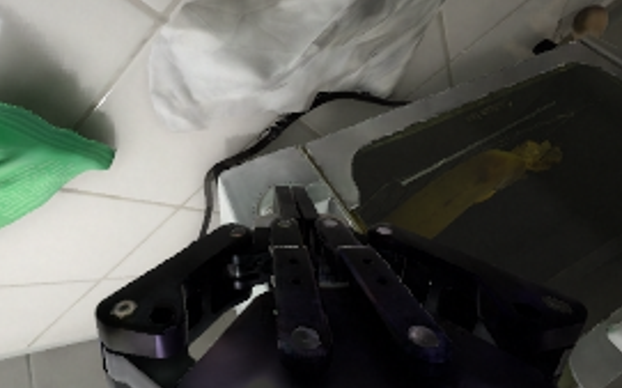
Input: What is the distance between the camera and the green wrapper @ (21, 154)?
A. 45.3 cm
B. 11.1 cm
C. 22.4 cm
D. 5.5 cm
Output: B
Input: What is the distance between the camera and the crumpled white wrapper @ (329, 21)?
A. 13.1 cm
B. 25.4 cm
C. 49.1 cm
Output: A
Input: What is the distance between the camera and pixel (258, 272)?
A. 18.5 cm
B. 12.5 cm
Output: B
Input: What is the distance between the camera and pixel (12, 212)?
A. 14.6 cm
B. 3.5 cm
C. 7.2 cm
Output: A
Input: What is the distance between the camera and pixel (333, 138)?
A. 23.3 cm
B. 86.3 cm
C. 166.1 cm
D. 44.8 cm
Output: A
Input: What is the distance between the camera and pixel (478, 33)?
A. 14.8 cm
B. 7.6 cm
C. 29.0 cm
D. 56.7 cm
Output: C
